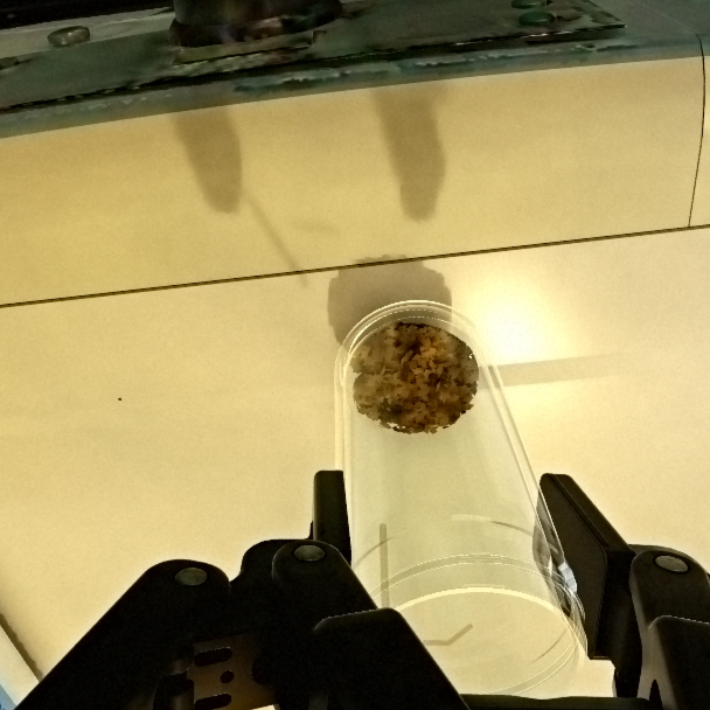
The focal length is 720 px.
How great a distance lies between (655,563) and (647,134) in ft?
0.398

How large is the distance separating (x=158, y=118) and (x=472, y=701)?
16.1 cm

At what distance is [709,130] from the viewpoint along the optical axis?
0.636 feet

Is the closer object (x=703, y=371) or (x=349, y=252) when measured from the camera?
(x=349, y=252)

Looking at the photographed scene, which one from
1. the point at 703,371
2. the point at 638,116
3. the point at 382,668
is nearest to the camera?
the point at 382,668

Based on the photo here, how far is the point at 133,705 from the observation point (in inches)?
3.47

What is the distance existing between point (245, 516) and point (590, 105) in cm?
18.1

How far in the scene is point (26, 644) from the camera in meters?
0.307

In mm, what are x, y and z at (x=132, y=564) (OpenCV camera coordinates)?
(-88, 82, 282)

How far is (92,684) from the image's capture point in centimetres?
8.7

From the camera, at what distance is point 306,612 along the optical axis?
10.3cm

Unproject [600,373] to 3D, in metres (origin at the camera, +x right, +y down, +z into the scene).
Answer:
(0.080, 0.006, 0.238)

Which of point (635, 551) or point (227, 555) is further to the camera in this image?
point (227, 555)

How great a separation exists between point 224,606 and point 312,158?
125 mm

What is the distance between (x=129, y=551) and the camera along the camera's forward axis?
27.8cm

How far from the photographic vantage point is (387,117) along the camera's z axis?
0.191 meters

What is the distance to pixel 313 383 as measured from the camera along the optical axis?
0.770 feet

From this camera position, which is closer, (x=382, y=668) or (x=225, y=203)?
(x=382, y=668)

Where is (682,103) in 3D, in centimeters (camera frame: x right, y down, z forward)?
(8.6, -6.6, 19.1)

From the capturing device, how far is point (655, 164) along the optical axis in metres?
0.198

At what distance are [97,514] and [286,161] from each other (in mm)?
154

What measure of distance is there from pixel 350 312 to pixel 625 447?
11.2 cm

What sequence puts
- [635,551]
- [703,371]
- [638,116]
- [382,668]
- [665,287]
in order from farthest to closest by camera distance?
1. [703,371]
2. [665,287]
3. [638,116]
4. [635,551]
5. [382,668]
